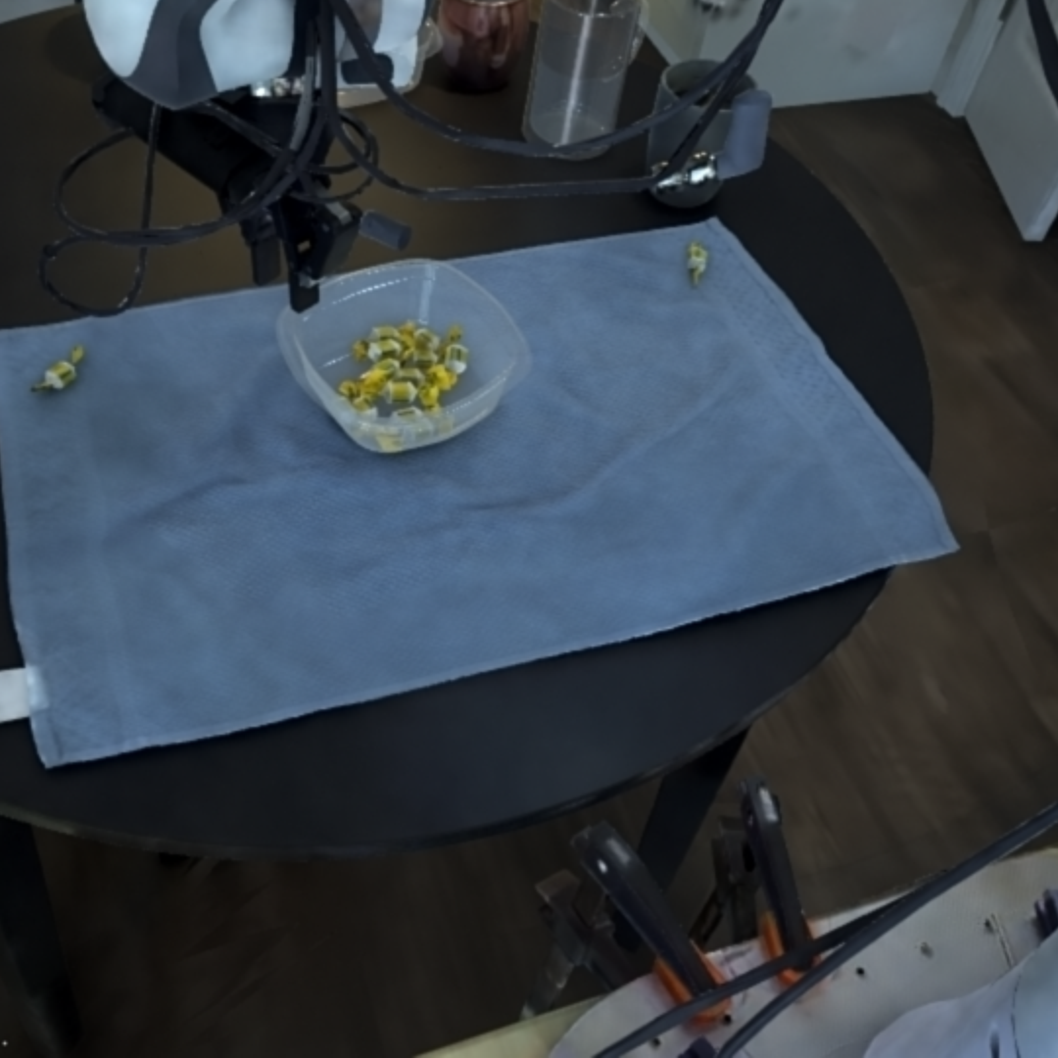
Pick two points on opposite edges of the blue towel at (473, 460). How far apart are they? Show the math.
Actual size ≈ 66.5 cm
Endpoints: (8, 552), (851, 386)
Apparent size = √((851 - 8)² + (552 - 386)²) = 859 px
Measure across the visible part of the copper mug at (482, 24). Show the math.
Actual size ≈ 8.9 cm
Endpoints: (439, 19), (526, 31)
Apparent size = √((526 - 439)² + (31 - 19)²) = 88 px
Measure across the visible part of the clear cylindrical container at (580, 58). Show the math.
Actual size ≈ 8.7 cm
Endpoints: (535, 51), (628, 66)
Apparent size = √((628 - 535)² + (66 - 51)²) = 94 px
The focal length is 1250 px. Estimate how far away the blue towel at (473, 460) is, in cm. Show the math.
Depth = focal length · actual size / apparent size = 1250 · 66.5 / 859 = 96.8 cm
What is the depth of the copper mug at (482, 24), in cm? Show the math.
Depth = focal length · actual size / apparent size = 1250 · 8.9 / 88 = 126.4 cm
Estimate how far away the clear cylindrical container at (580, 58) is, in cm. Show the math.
Depth = focal length · actual size / apparent size = 1250 · 8.7 / 94 = 115.7 cm
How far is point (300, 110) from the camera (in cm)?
61.4
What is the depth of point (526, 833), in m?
1.556
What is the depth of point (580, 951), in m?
0.725
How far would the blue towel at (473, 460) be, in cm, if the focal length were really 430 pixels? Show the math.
Depth = focal length · actual size / apparent size = 430 · 66.5 / 859 = 33.3 cm
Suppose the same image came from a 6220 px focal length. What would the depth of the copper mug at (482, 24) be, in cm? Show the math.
Depth = focal length · actual size / apparent size = 6220 · 8.9 / 88 = 629.1 cm
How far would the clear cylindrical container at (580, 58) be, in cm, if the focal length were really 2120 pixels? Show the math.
Depth = focal length · actual size / apparent size = 2120 · 8.7 / 94 = 196.2 cm
